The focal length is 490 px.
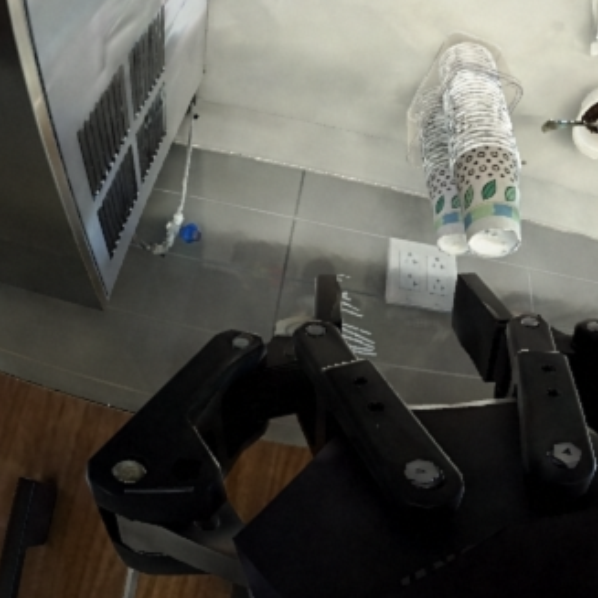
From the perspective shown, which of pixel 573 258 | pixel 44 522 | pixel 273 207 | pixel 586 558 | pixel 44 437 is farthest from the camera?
pixel 573 258

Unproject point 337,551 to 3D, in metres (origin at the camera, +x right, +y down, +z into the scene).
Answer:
(0.005, 0.038, 0.066)

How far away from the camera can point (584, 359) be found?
0.115 meters

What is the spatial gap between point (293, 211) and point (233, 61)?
270 mm

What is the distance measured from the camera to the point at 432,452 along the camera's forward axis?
77mm

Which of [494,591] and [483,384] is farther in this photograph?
[483,384]

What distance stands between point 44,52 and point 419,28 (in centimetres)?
55.2

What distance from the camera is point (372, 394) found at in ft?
0.301

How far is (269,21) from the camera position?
651mm

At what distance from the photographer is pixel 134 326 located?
0.628 meters

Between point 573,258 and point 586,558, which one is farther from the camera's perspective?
point 573,258

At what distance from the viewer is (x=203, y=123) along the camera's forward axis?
79.1 centimetres

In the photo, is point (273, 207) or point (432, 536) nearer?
point (432, 536)

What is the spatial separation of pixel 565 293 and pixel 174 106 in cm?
70.3

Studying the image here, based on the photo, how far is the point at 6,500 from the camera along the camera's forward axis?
21.6 centimetres

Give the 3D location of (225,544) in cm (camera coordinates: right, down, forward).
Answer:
(-1.3, 4.2, 7.7)

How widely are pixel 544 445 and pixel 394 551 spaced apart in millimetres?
32

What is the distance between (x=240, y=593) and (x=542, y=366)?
0.169m

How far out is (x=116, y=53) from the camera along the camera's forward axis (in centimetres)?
38.3

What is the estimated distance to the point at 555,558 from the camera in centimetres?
3.7

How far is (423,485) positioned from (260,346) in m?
0.058

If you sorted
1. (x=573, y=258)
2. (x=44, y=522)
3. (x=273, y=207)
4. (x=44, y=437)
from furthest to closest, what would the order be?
1. (x=573, y=258)
2. (x=273, y=207)
3. (x=44, y=437)
4. (x=44, y=522)

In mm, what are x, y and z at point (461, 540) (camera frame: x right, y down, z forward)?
(24, 37, 66)
